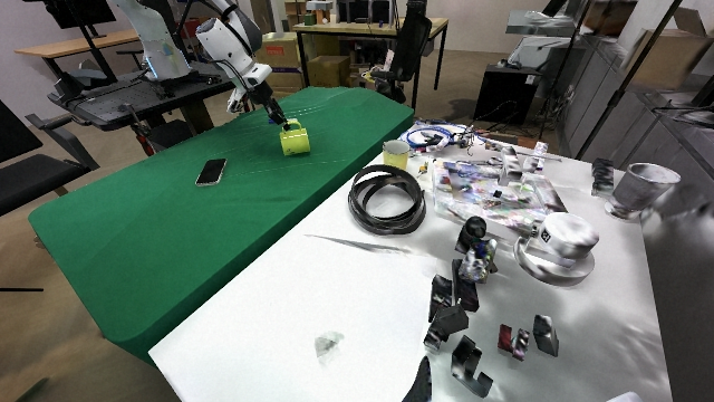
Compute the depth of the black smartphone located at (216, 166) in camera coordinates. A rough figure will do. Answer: Seen from the camera, the black smartphone located at (216, 166) lies at a depth of 37 inches.
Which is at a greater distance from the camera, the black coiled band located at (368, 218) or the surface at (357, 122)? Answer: Out of the black coiled band located at (368, 218) and the surface at (357, 122), the one further from the camera is the surface at (357, 122).
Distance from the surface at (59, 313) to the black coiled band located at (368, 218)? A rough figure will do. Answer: The 3D distance between the black coiled band located at (368, 218) and the surface at (59, 313) comes to 69 inches.
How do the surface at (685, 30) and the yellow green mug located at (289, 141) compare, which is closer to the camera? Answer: Comparing the surface at (685, 30) with the yellow green mug located at (289, 141), the nearer to the camera is the yellow green mug located at (289, 141).
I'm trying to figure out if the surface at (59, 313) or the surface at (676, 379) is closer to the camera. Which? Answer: In the comparison between the surface at (59, 313) and the surface at (676, 379), the closer to the camera is the surface at (676, 379).
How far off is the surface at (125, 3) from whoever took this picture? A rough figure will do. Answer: As far as I can tell, the surface at (125, 3) is 37 inches from the camera.
